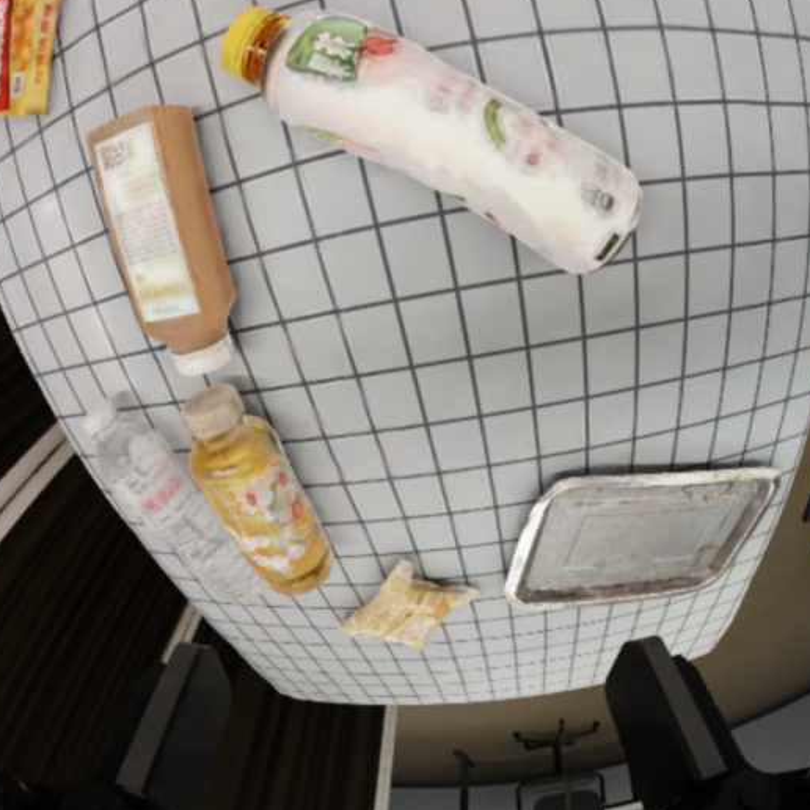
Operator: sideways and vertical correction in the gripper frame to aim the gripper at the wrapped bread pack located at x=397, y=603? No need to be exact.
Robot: 1cm left, 24cm down
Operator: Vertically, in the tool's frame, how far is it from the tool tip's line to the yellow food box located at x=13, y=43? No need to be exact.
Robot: 24cm up
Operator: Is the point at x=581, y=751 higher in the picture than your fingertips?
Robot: No
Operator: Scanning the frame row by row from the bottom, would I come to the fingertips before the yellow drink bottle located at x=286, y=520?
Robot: Yes
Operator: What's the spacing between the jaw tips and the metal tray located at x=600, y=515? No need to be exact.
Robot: Around 32cm
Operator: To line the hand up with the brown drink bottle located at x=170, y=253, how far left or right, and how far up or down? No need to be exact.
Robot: 13cm left, 7cm up
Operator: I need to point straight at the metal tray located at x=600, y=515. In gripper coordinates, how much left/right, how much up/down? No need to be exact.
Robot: 16cm right, 15cm down
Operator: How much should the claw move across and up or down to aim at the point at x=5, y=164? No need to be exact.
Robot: 32cm left, 16cm up
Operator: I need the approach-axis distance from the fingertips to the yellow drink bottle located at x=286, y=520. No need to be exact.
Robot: Around 20cm
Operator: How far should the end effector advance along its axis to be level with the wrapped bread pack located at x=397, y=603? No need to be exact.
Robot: Around 24cm
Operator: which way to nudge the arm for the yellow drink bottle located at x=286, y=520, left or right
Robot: Left
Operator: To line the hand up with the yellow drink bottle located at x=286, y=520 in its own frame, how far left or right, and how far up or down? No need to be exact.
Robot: 9cm left, 12cm down
